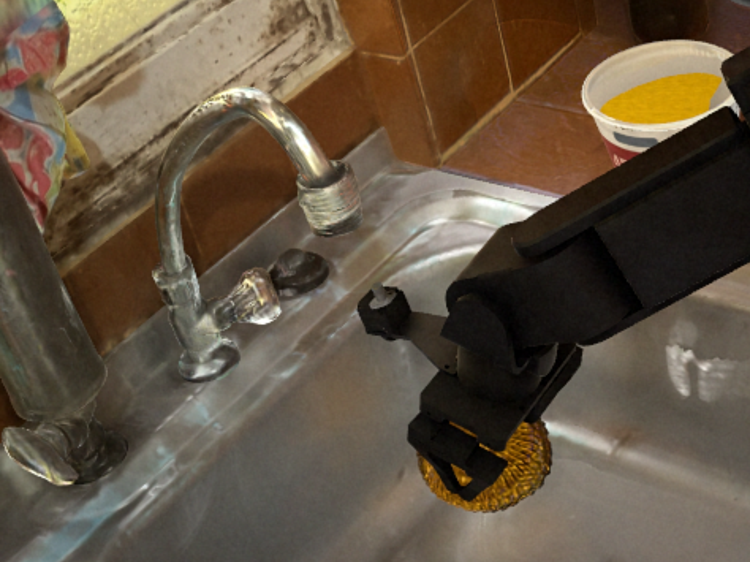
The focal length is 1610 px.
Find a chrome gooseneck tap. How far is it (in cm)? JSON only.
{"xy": [333, 214], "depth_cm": 88.9}
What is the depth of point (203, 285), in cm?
112.0
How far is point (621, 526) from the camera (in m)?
1.120
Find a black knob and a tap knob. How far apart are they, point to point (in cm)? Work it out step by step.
Black knob: pixel (290, 263), depth: about 113.5 cm
Tap knob: pixel (253, 303), depth: about 106.0 cm
Difference across the image: about 3.1 cm
Depth difference = 113.5 - 106.0 = 7.5 cm
Total distance = sqrt(difference across the image^2 + depth difference^2) = sqrt(3.1^2 + 7.5^2) = 8.1 cm
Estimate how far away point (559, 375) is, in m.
1.086
